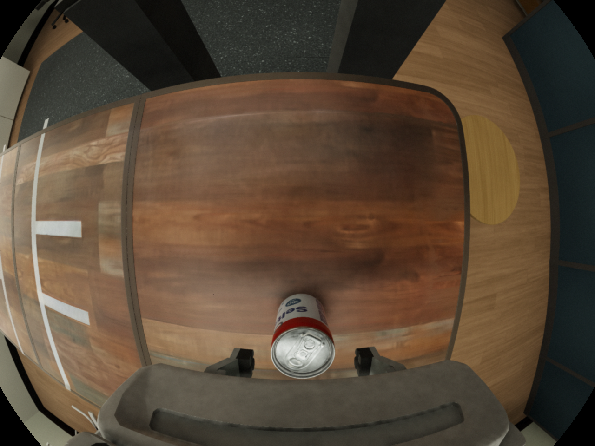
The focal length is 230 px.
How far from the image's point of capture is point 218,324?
25.6cm

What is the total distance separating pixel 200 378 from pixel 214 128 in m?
0.254

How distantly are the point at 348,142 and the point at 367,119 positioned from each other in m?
0.041

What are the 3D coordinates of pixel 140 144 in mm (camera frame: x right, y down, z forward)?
(-210, -105, 252)

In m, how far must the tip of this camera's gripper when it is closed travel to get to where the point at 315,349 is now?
0.014

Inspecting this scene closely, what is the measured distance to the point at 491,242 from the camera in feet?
3.177

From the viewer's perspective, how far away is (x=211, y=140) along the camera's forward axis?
0.829 feet

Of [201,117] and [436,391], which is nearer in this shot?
[436,391]

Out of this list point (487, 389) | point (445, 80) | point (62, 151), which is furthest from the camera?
point (445, 80)

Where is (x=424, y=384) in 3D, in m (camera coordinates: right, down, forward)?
(0.067, 0.086, 0.091)

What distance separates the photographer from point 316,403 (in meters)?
0.088

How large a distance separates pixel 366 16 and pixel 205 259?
1.506 ft

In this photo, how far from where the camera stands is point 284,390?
98 mm

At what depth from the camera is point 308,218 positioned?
25.5 cm

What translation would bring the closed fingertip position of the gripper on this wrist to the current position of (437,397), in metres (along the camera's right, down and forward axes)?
(0.064, -0.016, -0.081)

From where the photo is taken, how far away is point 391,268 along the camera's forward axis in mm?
256

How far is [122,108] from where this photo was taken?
25.1cm

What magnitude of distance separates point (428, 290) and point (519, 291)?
1.491 metres

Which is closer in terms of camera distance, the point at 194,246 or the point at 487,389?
the point at 487,389

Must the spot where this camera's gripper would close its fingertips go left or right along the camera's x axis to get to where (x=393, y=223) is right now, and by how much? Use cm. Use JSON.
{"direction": "right", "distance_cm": 10.5}

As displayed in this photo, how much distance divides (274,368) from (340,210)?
21.3cm

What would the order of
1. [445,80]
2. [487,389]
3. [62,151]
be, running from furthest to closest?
[445,80]
[62,151]
[487,389]

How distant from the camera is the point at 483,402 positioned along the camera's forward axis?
0.207 ft

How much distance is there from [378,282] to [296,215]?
123mm

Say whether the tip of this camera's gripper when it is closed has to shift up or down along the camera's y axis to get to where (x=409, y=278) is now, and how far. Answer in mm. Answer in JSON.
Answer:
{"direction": "up", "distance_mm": 35}

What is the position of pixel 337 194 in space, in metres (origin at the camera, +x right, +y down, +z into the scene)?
(0.044, -0.031, 0.254)

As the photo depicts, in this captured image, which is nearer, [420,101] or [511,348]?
[420,101]
